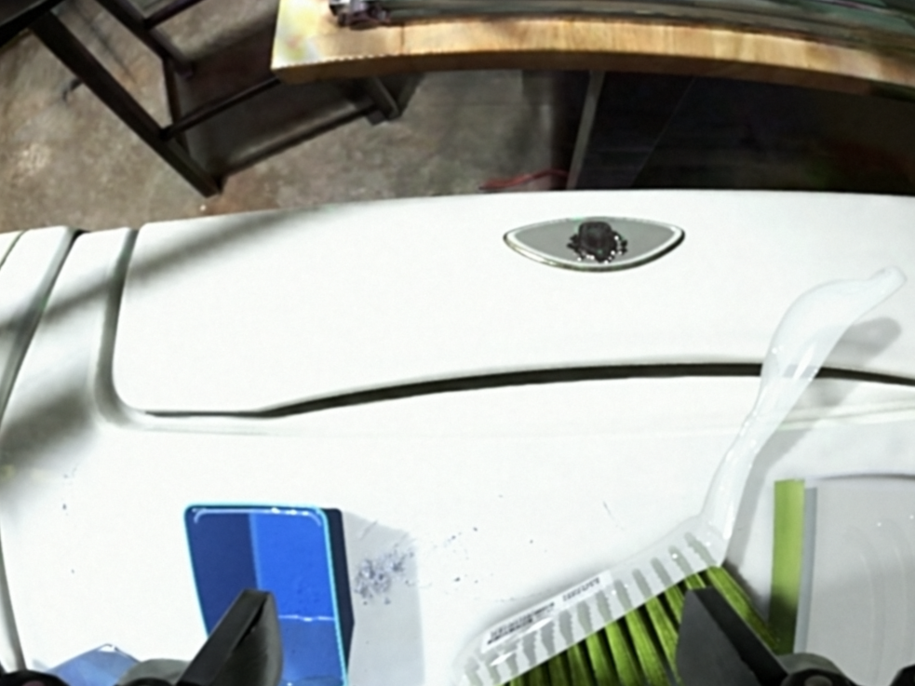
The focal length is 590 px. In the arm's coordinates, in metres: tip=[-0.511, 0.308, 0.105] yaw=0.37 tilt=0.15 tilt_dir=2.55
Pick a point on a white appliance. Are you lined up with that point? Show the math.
White appliance: pixel (481, 301)
Spot straight below the gripper: (499, 494)
Offset right in the image ≈ -0.010 m
Offset up in the image ≈ 0.084 m
Image right, in the arm's axes = (cos(yaw), sin(yaw)) = (cos(0.37), sin(0.37)) = (0.932, 0.362)
Image up, in the arm's axes = (-sin(yaw), cos(yaw)) = (-0.362, 0.932)
Move = offset right × image right + offset up × image up = -0.010 × (0.932, 0.362) + 0.084 × (-0.362, 0.932) = (-0.040, 0.075) m
Target = tip + move = (-0.511, 0.308) + (-0.040, 0.075) = (-0.551, 0.383) m
Length of the move = √((-0.040)² + 0.075²) = 0.085 m
Lined up (within 0.02 m)? 0.085 ≥ 0.02, so no
